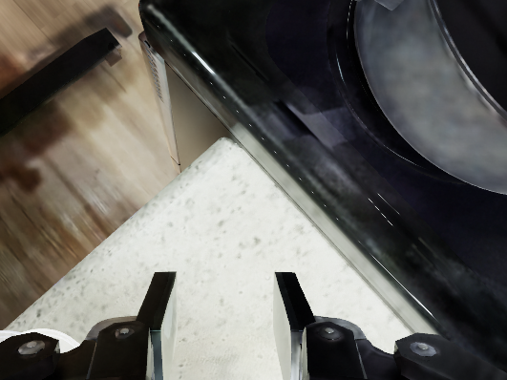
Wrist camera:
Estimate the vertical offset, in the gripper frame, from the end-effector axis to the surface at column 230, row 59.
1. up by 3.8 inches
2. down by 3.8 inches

1. up by 3.8 inches

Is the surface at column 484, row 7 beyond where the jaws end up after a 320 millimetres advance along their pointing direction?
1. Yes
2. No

2. No

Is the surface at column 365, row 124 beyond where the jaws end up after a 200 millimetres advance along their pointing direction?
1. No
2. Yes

1. No

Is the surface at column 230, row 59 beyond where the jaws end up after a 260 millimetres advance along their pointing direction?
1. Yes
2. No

2. No

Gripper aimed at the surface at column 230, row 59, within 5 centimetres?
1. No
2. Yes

1. No

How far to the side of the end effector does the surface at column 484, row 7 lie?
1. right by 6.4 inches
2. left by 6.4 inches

1. right by 6.4 inches

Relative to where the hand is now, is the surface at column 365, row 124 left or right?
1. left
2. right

2. right

